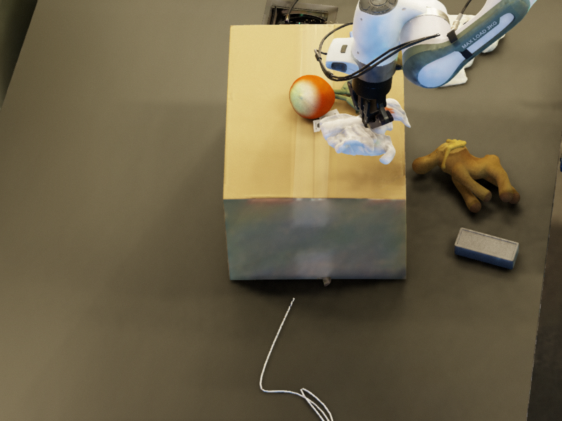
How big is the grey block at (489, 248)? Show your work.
Physical size ≈ 12.9 cm
Endpoints: (456, 240), (516, 256)
Size in pixels = √((516 - 456)² + (256 - 240)²) = 62 px
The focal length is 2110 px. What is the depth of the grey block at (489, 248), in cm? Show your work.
Distance from the camera = focal length × physical size / size in pixels = 2110 × 12.9 / 62 = 439.0 cm
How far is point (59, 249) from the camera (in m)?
4.380
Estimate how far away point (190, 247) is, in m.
4.370
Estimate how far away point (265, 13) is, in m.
4.761
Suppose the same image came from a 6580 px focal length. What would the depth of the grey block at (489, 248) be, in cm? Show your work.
Distance from the camera = focal length × physical size / size in pixels = 6580 × 12.9 / 62 = 1369.1 cm
